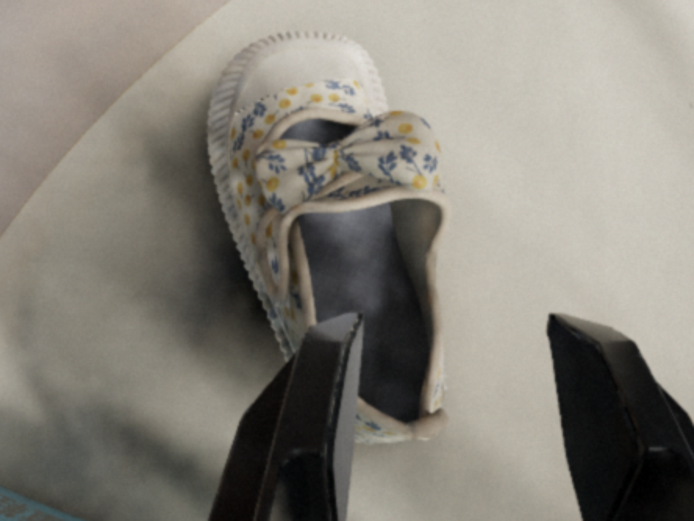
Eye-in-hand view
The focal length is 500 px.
<question>Does the surface at (397,85) or the surface at (14,310) sit farther from the camera?
a) the surface at (397,85) b) the surface at (14,310)</question>
<answer>a) the surface at (397,85)</answer>
<question>Distance from the floral shoe near (354,204) to the surface at (14,310)?
a) 41 millimeters b) 84 millimeters c) 349 millimeters d) 171 millimeters</question>
<answer>d) 171 millimeters</answer>
<question>Give the depth of the floral shoe near (354,204) relative to the camera.
a) 146 millimeters b) 222 millimeters c) 338 millimeters d) 515 millimeters</question>
<answer>a) 146 millimeters</answer>
<question>If I'm looking through this camera, how far away is the surface at (577,155)?
a) 122 millimeters b) 252 millimeters</question>
<answer>b) 252 millimeters</answer>
<question>Let me know the depth of the surface at (466,443).
a) 210 millimeters b) 450 millimeters c) 46 millimeters d) 98 millimeters</question>
<answer>a) 210 millimeters</answer>
